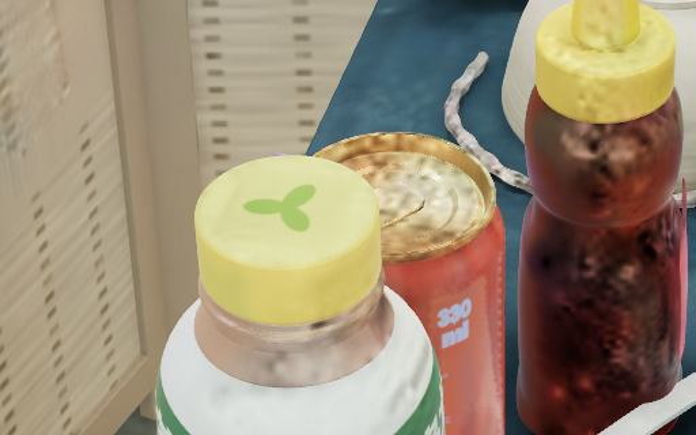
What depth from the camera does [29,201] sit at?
1769mm

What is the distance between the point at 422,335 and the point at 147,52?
1.258 meters

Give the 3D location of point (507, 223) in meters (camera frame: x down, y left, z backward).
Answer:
(0.002, -0.055, -0.911)

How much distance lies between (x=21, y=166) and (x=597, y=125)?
103.3 centimetres

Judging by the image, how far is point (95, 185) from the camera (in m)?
1.847

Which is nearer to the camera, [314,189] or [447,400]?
[314,189]

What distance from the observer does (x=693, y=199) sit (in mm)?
911

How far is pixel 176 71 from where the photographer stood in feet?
6.056

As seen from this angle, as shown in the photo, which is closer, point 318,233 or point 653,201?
point 318,233

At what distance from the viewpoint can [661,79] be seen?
29.56 inches

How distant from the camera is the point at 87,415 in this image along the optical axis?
1924 millimetres

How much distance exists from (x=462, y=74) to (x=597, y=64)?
0.785ft

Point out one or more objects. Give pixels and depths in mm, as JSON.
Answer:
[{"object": "honey bottle", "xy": [568, 290], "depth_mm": 783}]

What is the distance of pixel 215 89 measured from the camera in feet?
6.114

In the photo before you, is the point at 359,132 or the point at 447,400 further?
the point at 359,132

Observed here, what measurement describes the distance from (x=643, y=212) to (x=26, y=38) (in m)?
0.993

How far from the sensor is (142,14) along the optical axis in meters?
1.818

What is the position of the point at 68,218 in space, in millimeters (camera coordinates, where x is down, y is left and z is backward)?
(0, 192, -1823)
